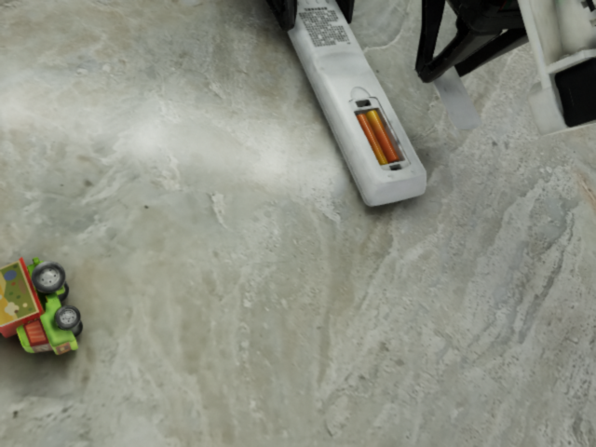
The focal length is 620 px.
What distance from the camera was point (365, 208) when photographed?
0.43 meters

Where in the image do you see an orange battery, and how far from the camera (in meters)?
[384,142], 0.441 meters

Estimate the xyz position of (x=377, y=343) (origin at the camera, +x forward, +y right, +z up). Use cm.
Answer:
(39.1, 5.0, -7.5)

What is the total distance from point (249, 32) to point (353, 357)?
0.829 feet

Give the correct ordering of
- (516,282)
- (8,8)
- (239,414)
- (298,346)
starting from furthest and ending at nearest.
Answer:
(516,282), (8,8), (298,346), (239,414)

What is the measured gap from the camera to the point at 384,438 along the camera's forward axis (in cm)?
36.5

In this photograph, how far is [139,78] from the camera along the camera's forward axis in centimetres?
42.0

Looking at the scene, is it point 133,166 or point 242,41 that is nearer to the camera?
point 133,166

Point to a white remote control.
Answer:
(324, 65)

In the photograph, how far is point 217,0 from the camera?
0.47m

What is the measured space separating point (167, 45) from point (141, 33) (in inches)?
0.75

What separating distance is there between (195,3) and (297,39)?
0.266 ft

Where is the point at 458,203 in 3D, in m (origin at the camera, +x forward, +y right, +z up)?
(0.463, 0.119, 0.015)

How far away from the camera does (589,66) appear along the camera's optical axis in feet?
1.05

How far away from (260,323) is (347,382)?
63 mm

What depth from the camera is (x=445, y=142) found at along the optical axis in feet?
1.60

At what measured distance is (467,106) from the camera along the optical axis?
1.429 feet

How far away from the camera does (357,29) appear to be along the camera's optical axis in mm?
509

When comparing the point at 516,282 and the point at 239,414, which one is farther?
the point at 516,282
